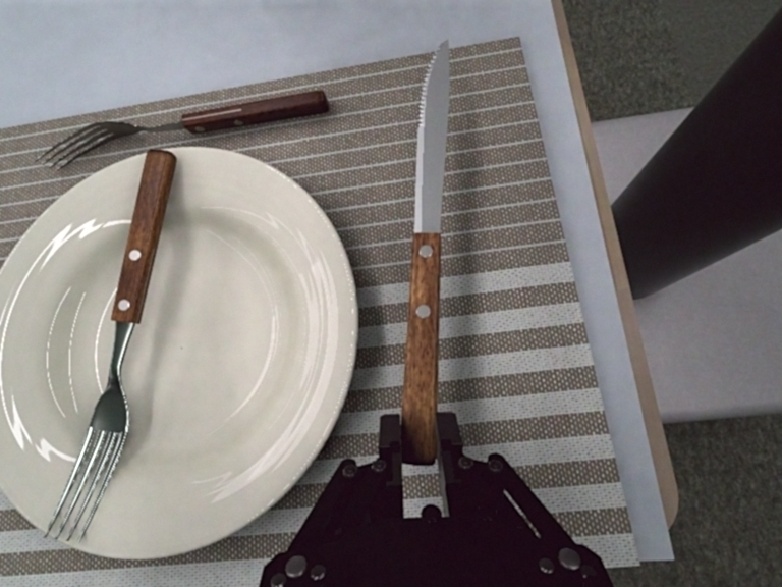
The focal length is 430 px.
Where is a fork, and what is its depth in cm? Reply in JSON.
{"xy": [157, 160], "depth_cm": 24.5}
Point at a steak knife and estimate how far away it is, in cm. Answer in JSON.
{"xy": [426, 278], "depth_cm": 19.1}
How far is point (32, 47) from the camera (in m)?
0.332
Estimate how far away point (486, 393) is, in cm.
22.9
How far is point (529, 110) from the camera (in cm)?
26.5
